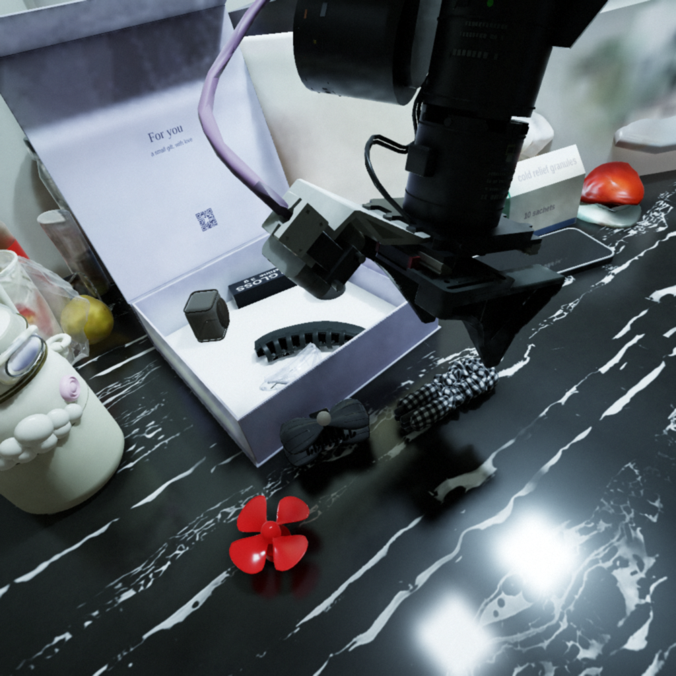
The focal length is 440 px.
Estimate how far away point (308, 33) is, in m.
0.230
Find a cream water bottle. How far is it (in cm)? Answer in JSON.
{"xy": [39, 455], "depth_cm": 31.2}
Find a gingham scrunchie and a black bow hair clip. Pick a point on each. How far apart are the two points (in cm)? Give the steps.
Gingham scrunchie: at (434, 397), depth ≈ 37.1 cm
Black bow hair clip: at (311, 435), depth ≈ 33.3 cm
Offset in the image plane ≈ 10.3 cm
Depth offset = 37.1 - 33.3 = 3.8 cm
Distance = √(offset in the image plane² + depth offset²) = √(10.3² + 3.8²) = 11.0 cm
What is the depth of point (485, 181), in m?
0.228
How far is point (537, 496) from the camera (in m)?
0.310
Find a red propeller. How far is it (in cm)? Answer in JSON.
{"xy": [285, 552], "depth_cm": 28.2}
